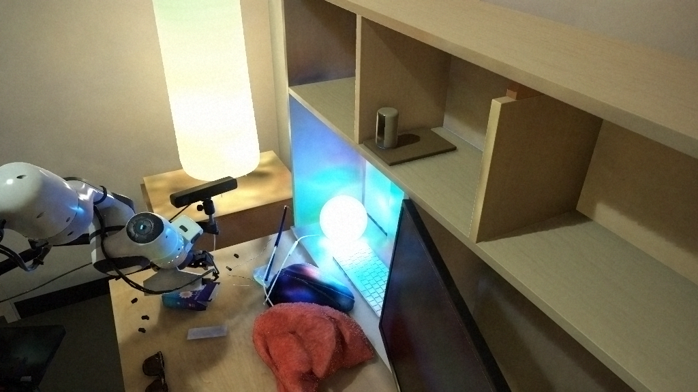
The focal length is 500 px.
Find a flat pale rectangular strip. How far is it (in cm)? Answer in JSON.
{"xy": [215, 331], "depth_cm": 123.6}
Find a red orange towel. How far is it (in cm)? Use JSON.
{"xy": [305, 346], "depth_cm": 108.3}
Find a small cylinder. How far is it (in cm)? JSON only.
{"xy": [388, 130], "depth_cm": 98.5}
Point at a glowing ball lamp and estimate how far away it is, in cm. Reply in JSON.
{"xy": [343, 214], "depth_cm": 144.3}
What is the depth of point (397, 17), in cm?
82.1
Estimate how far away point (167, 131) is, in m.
2.153
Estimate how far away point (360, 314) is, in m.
1.279
